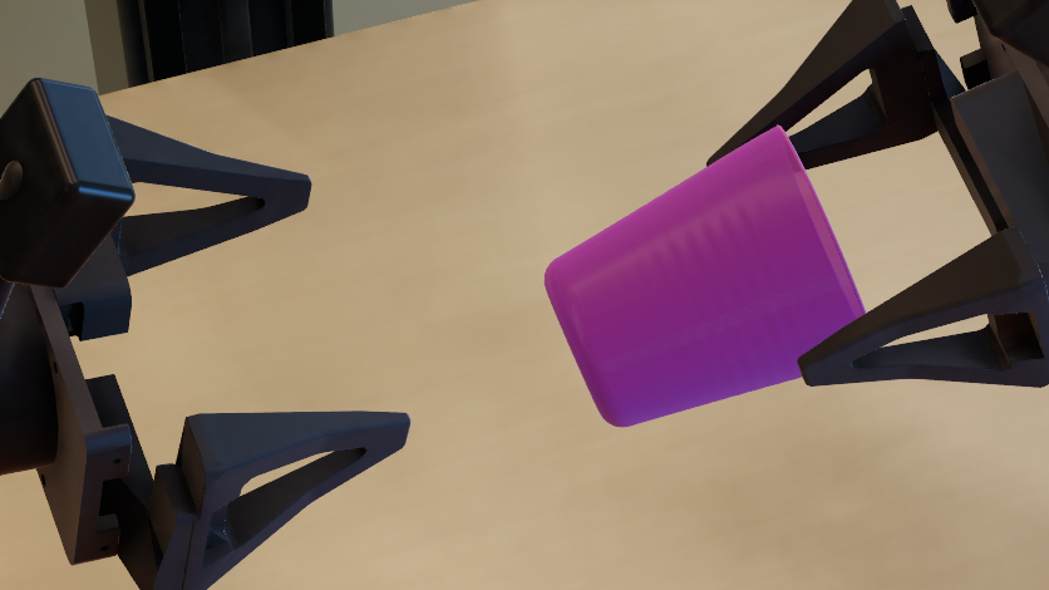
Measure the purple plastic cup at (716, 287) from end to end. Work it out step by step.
Actual size ≈ 8.7 cm
Opposite edges: (574, 358), (833, 229)
Size in the image = sqrt((833 - 574)^2 + (358 - 229)^2) = 289 px
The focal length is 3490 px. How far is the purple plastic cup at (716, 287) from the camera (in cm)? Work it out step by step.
Depth = focal length * actual size / size in the image = 3490 * 8.7 / 289 = 105.1 cm
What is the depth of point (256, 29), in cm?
163.7
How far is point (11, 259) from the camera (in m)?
0.941
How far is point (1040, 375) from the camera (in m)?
1.066
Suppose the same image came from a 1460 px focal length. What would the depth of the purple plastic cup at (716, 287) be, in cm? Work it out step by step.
Depth = focal length * actual size / size in the image = 1460 * 8.7 / 289 = 44.0 cm
